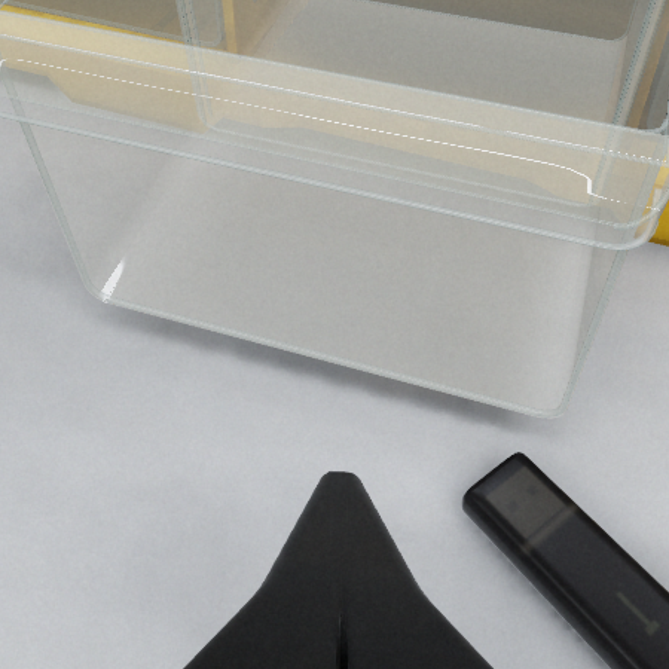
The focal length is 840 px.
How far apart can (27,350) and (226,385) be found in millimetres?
53

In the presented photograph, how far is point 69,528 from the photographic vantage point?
0.610 ft

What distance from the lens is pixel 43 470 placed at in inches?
7.66

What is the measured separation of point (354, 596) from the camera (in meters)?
0.079

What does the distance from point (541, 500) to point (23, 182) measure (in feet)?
0.588

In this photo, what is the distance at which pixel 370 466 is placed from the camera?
0.195 metres

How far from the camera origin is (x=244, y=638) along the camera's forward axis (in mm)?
71

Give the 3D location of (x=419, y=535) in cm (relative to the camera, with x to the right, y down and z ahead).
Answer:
(1.8, 4.2, 18.5)

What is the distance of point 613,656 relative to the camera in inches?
6.40

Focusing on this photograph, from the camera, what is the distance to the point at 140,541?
184 millimetres

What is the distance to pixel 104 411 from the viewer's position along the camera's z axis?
204 mm

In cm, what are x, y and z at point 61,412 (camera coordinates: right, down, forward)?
(-6.5, 1.8, 20.4)

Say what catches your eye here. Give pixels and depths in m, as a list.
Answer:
- black usb flash drive [541, 522]: 0.177 m

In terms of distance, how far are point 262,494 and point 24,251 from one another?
0.342 feet
